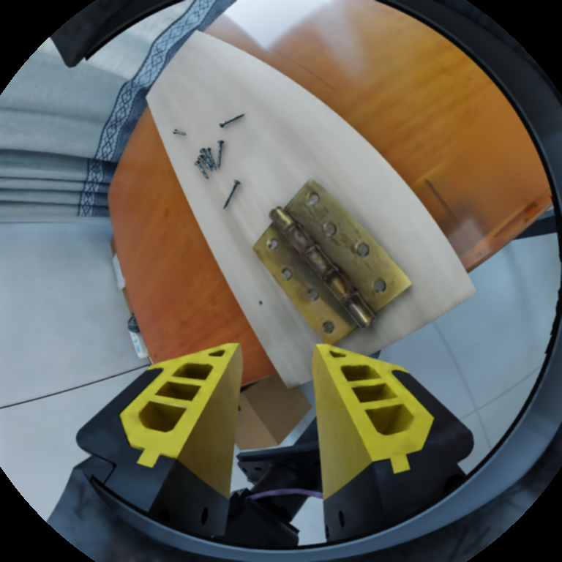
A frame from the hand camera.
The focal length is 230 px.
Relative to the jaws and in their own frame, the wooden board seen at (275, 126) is 0 cm left, 11 cm up and 14 cm forward.
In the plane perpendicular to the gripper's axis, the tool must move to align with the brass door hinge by 4 cm right and 1 cm up.
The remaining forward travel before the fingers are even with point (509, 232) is 5 cm.
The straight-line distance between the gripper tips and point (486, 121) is 24 cm.
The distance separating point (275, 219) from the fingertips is 10 cm.
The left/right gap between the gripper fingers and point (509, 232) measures 18 cm right.
